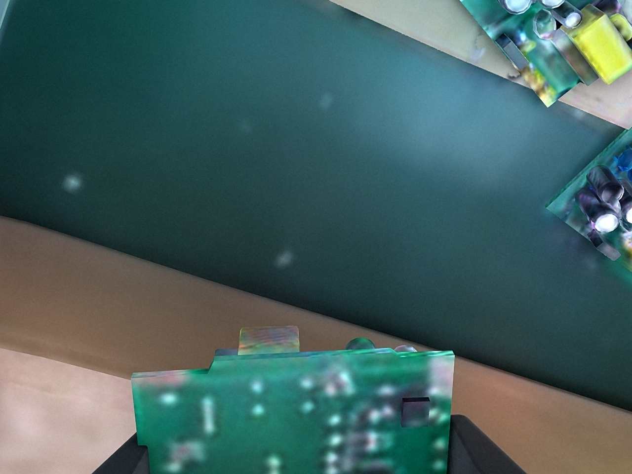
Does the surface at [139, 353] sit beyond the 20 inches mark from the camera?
Nope
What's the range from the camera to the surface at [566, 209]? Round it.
8 inches
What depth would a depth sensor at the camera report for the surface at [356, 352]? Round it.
4 inches
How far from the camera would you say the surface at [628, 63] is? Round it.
7 inches
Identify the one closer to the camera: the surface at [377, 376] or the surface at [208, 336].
The surface at [377, 376]
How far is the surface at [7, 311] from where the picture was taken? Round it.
6 inches
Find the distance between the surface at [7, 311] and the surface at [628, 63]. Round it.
7 inches
